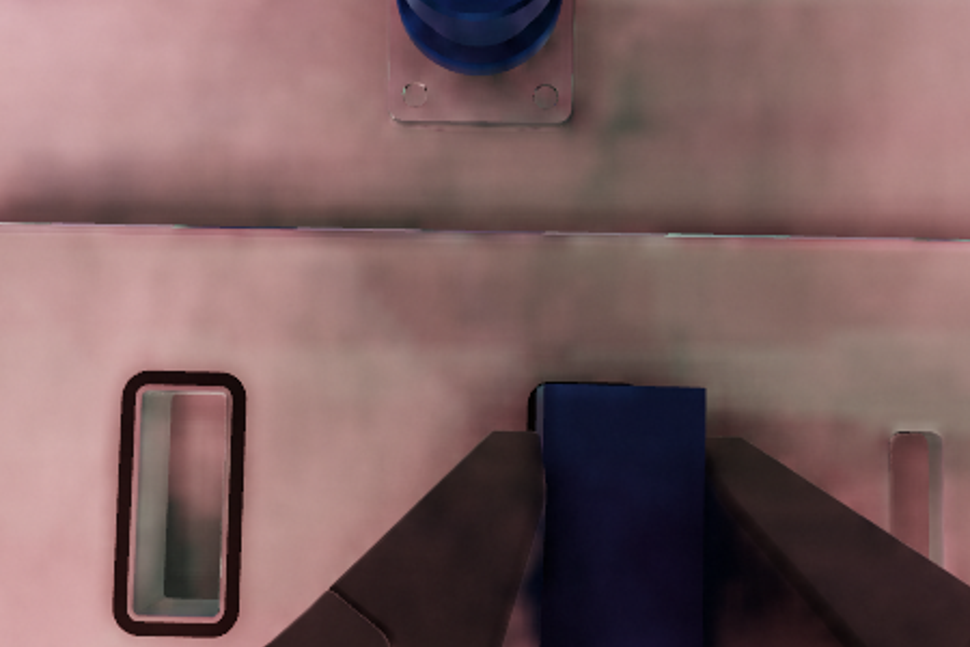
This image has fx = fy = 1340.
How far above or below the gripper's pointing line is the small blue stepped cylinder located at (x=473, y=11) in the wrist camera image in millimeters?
up 39
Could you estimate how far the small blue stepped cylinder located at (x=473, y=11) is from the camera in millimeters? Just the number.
102
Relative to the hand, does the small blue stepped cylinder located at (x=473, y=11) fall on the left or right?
left
